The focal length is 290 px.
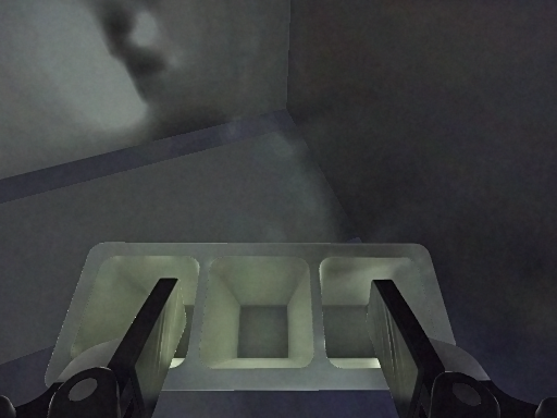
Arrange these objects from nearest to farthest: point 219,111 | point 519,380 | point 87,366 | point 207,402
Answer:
1. point 87,366
2. point 519,380
3. point 207,402
4. point 219,111

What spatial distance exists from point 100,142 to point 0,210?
0.075m

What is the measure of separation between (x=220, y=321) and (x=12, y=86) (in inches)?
6.74

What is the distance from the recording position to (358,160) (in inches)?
6.07

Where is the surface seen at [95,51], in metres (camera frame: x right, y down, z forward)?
(-0.101, -0.087, 0.160)

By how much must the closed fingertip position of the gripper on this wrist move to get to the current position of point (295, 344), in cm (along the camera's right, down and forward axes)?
(0.8, 2.9, 1.6)

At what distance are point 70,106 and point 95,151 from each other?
0.129 ft

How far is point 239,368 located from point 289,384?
17mm

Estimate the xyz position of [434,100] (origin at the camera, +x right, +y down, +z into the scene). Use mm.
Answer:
(51, -35, 95)

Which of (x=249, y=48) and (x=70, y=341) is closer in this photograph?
(x=70, y=341)

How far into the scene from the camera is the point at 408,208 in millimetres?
125

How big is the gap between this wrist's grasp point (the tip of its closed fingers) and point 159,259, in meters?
0.048

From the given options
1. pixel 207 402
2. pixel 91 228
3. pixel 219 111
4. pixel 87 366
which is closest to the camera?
pixel 87 366

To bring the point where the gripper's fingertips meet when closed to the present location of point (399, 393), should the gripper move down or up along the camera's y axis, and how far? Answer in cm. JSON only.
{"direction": "down", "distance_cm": 1.9}

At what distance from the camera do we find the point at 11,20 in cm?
13.8

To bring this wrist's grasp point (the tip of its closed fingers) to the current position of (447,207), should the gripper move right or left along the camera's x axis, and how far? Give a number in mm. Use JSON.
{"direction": "right", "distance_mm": 61}

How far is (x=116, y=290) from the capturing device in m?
0.122

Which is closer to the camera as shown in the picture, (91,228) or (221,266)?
(221,266)

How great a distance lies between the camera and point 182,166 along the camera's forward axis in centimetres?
21.0

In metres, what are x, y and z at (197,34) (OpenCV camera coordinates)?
(-0.048, -0.103, 0.172)

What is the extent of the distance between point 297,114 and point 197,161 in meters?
0.083

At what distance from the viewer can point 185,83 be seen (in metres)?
0.194

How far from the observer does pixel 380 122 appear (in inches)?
4.98

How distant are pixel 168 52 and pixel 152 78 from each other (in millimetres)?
20

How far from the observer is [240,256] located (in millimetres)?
116

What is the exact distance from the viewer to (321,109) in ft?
0.587

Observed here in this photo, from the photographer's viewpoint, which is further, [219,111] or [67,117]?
[219,111]
